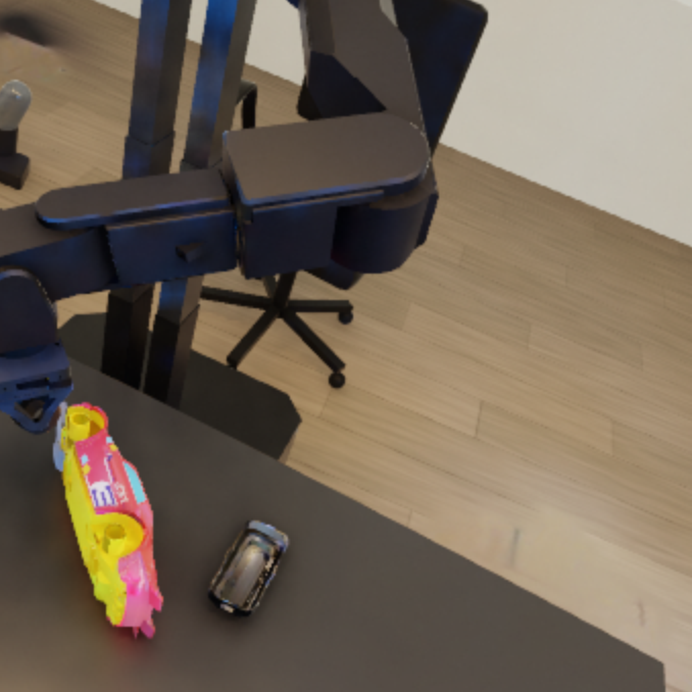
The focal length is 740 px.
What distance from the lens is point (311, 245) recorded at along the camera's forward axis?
0.639 m

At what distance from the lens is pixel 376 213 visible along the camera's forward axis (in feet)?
2.036

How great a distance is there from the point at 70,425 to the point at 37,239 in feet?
0.805

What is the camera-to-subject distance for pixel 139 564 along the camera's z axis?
2.162 feet

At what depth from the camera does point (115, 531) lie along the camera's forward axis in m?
0.681

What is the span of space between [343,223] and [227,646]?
431 millimetres

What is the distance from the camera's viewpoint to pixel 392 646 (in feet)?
2.565

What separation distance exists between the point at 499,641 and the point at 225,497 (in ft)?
1.175

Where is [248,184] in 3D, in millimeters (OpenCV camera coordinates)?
(-76, -123, 587)

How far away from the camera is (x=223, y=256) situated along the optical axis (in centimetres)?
63.7

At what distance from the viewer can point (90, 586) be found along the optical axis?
28.82 inches

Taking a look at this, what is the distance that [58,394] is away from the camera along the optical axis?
661 millimetres

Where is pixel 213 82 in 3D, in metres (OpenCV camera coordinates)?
(-0.188, -0.366, 1.079)

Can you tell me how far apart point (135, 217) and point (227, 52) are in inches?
21.49

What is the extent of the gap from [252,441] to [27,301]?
1093 mm

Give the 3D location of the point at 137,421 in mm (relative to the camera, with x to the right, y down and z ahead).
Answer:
(-260, 96, 916)

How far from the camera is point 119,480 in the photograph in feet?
2.351

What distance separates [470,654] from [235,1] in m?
0.865
